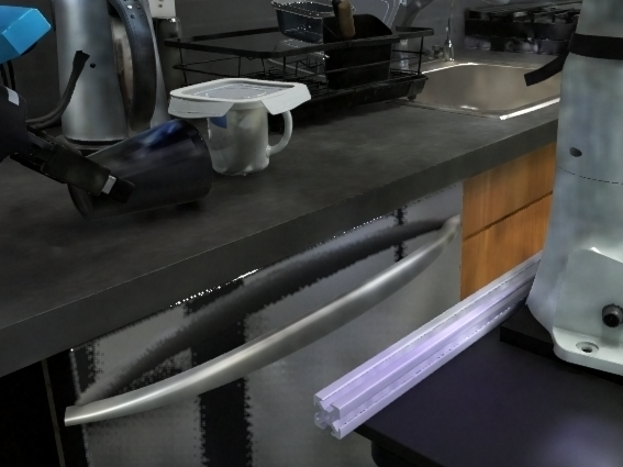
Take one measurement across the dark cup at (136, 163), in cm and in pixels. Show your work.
Real size: about 7.6 cm
Edges: (128, 138), (151, 209)
Apparent size = sqrt((151 - 128)^2 + (209 - 138)^2) = 75 px
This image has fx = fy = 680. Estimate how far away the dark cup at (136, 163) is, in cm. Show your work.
Depth = focal length * real size / apparent size = 680 * 7.6 / 75 = 68.9 cm
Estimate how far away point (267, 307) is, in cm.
69.1
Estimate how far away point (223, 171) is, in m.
0.83
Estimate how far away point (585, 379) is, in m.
0.53
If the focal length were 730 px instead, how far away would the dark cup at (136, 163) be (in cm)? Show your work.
Depth = focal length * real size / apparent size = 730 * 7.6 / 75 = 74.0 cm
